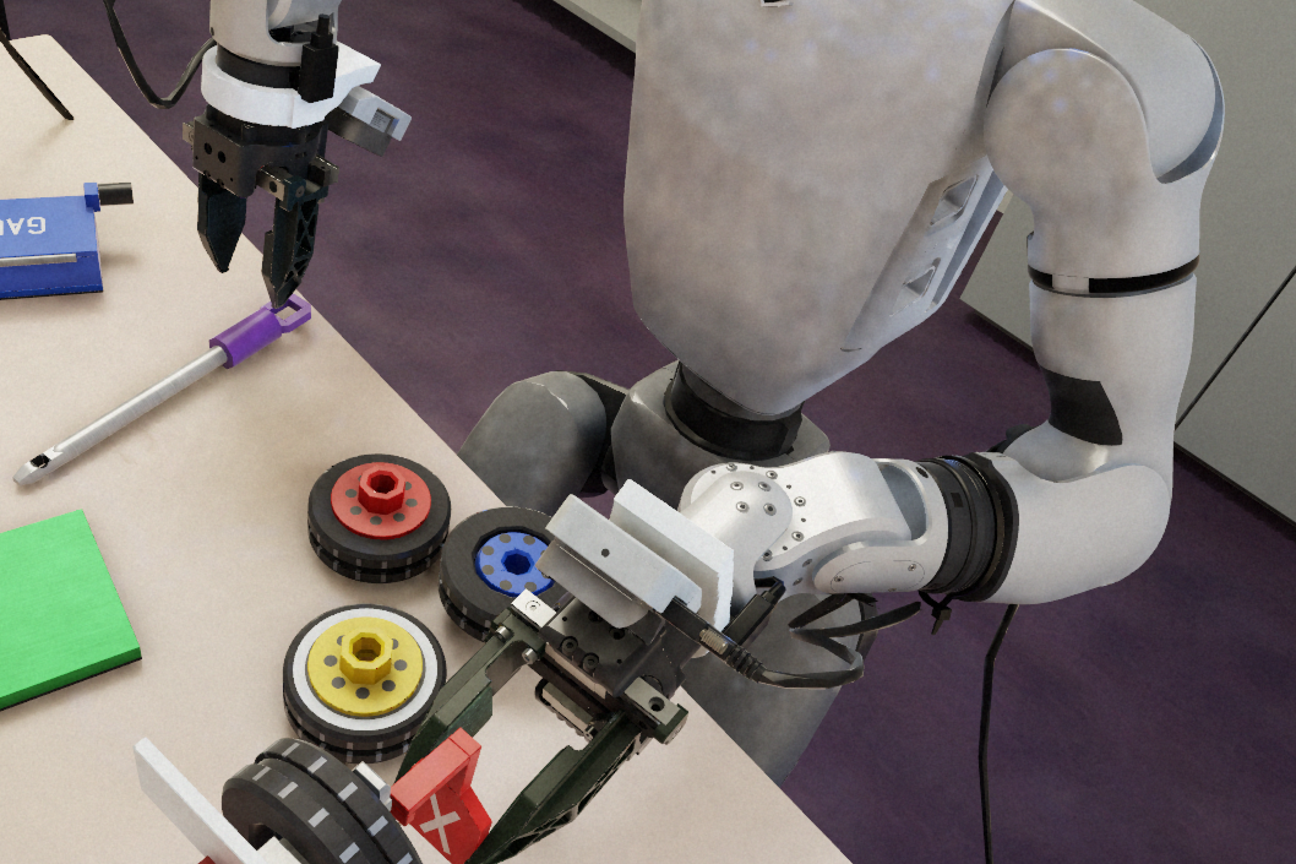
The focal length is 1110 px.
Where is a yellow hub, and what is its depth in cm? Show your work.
Position in the image: (355, 659)
Edge pixels: (307, 666), (422, 666)
Apparent span = 422 − 307 = 115 px
Actual span ≈ 5.0 cm
Depth = focal length × actual span / apparent span = 1110 × 5.0 / 115 = 48.3 cm
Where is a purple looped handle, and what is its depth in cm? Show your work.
Position in the image: (243, 337)
Edge pixels: (14, 481), (304, 301)
Apparent span = √((304 − 14)² + (481 − 301)²) = 341 px
Actual span ≈ 19.8 cm
Depth = focal length × actual span / apparent span = 1110 × 19.8 / 341 = 64.5 cm
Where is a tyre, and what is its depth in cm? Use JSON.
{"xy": [349, 734], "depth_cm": 46.6}
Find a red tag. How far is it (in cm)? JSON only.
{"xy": [455, 829], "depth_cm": 38.8}
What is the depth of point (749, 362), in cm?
65.1
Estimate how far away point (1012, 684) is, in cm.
156.6
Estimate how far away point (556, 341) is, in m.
1.969
